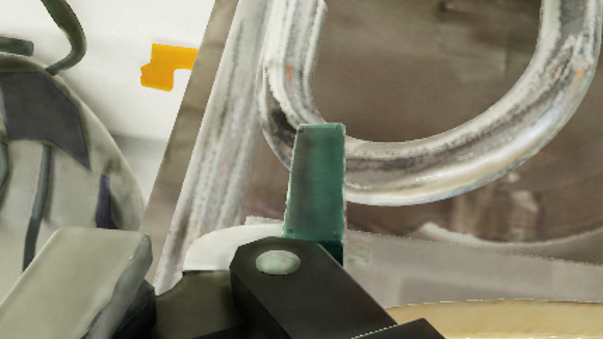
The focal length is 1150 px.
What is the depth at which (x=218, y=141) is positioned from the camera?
1.376 feet

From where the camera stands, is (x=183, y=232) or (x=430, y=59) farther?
(x=430, y=59)

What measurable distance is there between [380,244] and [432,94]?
3.63 inches

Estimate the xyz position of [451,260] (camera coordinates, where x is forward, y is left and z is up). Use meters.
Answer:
(0.398, -0.052, -0.032)

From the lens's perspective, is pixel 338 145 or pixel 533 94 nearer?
pixel 338 145

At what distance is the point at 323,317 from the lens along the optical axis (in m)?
0.113

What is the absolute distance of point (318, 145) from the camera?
15.5 cm

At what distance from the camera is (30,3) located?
4.853 feet

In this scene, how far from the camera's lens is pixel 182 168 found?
1.491ft

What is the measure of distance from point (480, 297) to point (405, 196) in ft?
0.342

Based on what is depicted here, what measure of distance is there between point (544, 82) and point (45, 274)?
20.4 centimetres

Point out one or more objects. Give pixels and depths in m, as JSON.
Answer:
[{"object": "faucet", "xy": [404, 166], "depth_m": 0.296}]

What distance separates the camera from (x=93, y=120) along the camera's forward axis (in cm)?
156.4

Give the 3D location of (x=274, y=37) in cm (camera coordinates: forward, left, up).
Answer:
(34.2, 0.8, 3.9)

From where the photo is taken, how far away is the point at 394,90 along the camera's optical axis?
0.473 m

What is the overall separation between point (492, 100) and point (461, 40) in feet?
0.112

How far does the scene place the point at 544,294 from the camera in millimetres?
390

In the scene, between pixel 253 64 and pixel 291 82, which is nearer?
pixel 291 82
